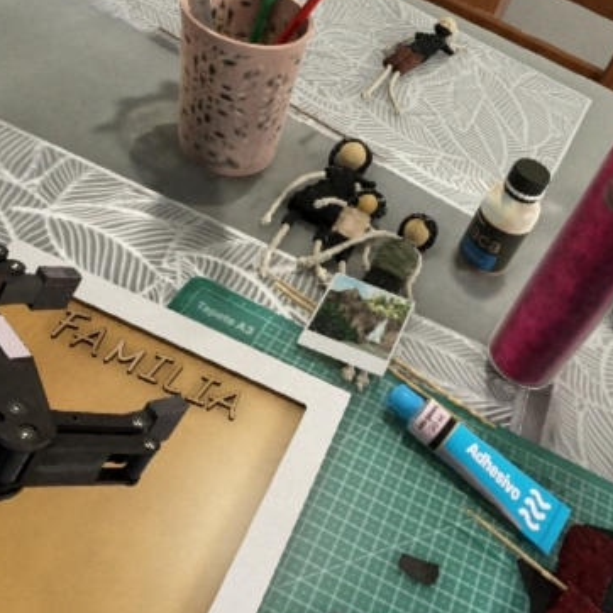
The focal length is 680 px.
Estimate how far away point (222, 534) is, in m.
0.36
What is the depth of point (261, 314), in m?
0.46
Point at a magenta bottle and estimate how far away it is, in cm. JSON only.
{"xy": [581, 287], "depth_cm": 40.9}
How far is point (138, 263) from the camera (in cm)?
46.1
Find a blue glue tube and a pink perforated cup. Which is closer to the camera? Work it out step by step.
Blue glue tube: pixel (485, 463), depth: about 41.2 cm
Pink perforated cup: pixel (248, 82), depth: about 46.9 cm
Depths: 41.2 < 46.9
Closer to the camera: blue glue tube
